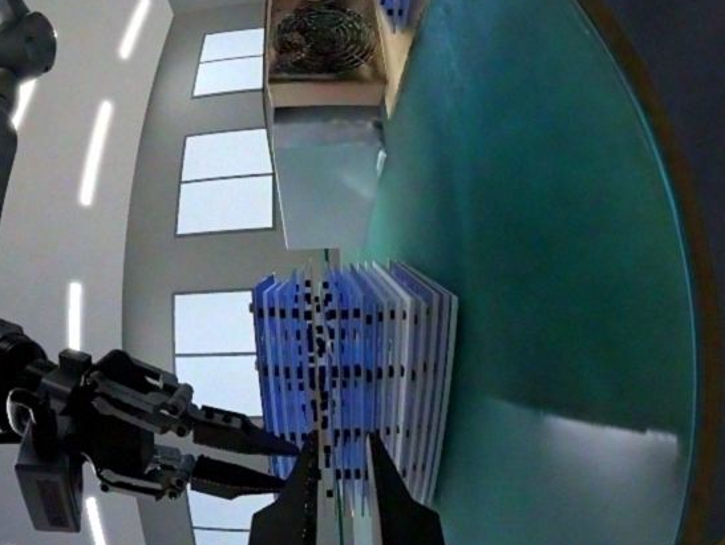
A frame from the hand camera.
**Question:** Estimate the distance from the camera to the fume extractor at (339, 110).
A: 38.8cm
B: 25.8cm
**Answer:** A

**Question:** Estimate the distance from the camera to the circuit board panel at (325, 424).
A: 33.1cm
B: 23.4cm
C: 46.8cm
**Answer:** B

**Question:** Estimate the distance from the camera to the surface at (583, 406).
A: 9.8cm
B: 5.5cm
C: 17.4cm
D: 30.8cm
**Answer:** A

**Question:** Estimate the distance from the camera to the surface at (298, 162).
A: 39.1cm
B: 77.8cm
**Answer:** A

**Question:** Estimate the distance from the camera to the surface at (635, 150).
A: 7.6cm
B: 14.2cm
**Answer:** A

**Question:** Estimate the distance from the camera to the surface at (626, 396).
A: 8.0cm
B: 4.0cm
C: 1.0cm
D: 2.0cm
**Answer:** A

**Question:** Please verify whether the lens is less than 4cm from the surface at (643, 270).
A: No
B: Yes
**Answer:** A

